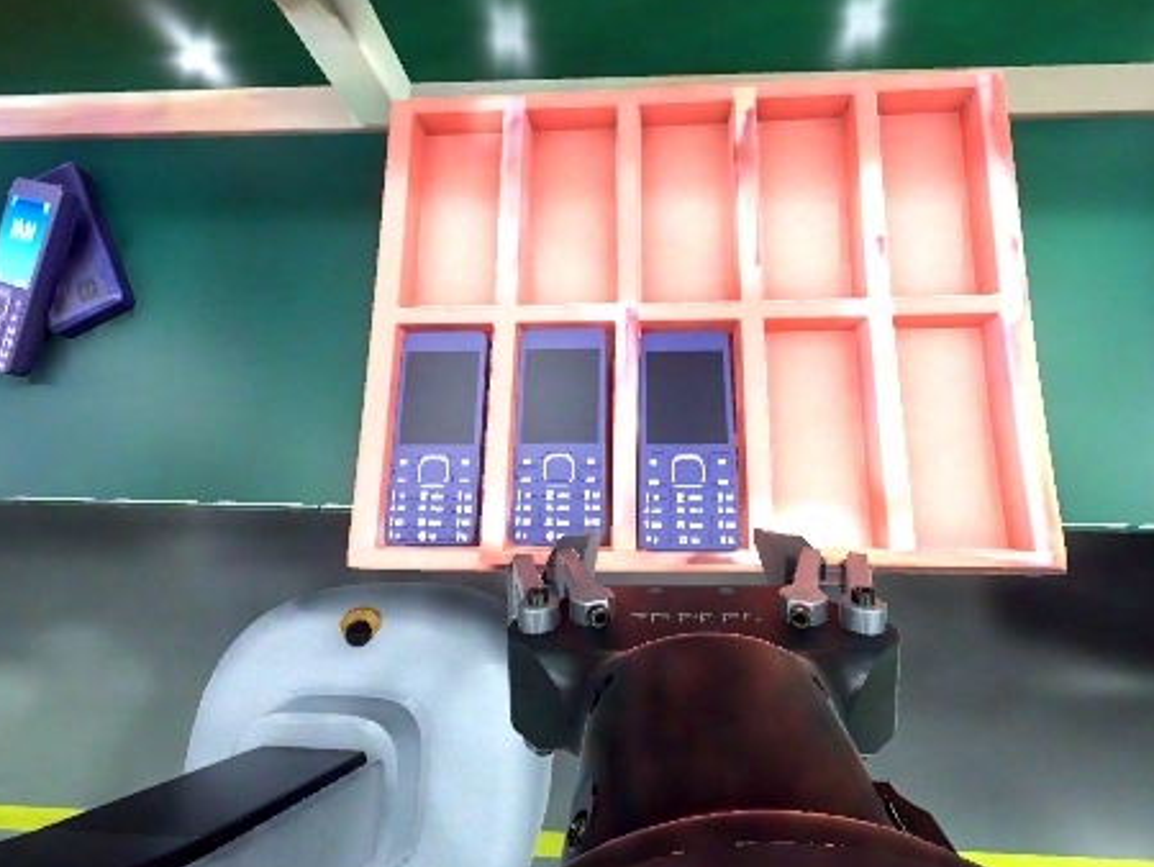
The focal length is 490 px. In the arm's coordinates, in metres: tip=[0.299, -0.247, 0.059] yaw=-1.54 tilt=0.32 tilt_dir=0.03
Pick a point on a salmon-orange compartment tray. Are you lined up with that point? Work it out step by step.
Salmon-orange compartment tray: at (883, 447)
Going straight down, the gripper lands at: (672, 530)
Offset right in the picture ≈ 0.120 m
Offset up in the picture ≈ 0.045 m
Picture right, in the arm's axes = (cos(yaw), sin(yaw)) = (cos(-1.54), sin(-1.54)) = (0.031, -1.000)
Picture up, in the arm's axes = (-sin(yaw), cos(yaw)) = (1.000, 0.031)
Move = offset right × picture right + offset up × picture up = 0.120 × (0.031, -1.000) + 0.045 × (1.000, 0.031) = (0.049, -0.119) m
Goal = tip + move = (0.299, -0.247) + (0.049, -0.119) = (0.348, -0.366) m
Length of the move = √(0.049² + (-0.119)²) = 0.129 m
Lined up (within 0.02 m)? 0.129 ≥ 0.02, so no
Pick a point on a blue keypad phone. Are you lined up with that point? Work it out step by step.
Blue keypad phone: at (675, 388)
Going straight down, the gripper lands at: (672, 530)
Offset right in the picture ≈ 0.005 m
Offset up in the picture ≈ 0.083 m
Picture right, in the arm's axes = (cos(yaw), sin(yaw)) = (cos(-1.54), sin(-1.54)) = (0.031, -1.000)
Picture up, in the arm's axes = (-sin(yaw), cos(yaw)) = (1.000, 0.031)
Move = offset right × picture right + offset up × picture up = 0.005 × (0.031, -1.000) + 0.083 × (1.000, 0.031) = (0.083, -0.002) m
Goal = tip + move = (0.299, -0.247) + (0.083, -0.002) = (0.382, -0.249) m
Length of the move = √(0.083² + (-0.002)²) = 0.083 m
Lined up (within 0.02 m)? 0.083 ≥ 0.02, so no
